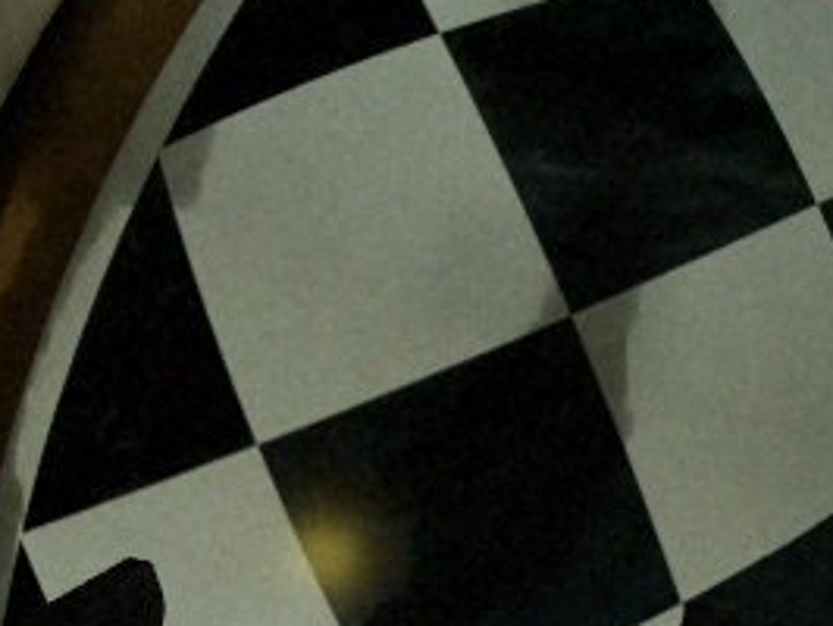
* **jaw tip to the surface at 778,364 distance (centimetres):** 39.8
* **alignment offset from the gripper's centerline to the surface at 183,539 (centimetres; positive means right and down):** [-18.6, 21.6]
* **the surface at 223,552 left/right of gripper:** left
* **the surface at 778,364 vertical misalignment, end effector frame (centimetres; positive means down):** 11.0
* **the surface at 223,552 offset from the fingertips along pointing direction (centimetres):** 21.4
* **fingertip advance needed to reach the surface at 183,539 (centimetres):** 21.6
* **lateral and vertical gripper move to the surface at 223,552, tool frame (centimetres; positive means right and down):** [-15.4, 22.2]
